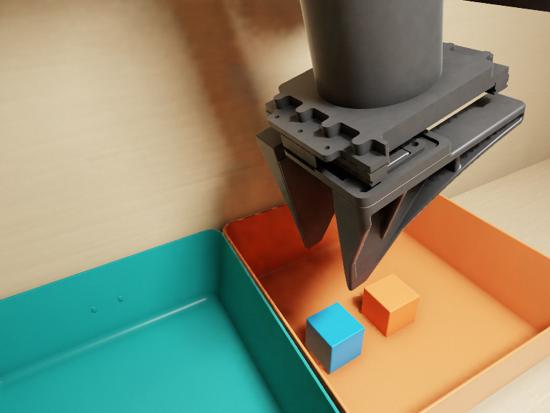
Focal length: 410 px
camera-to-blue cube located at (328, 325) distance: 28.4 centimetres
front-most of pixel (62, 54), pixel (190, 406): pixel (62, 54)
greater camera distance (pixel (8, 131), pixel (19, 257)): pixel (19, 257)
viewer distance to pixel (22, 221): 25.6 centimetres
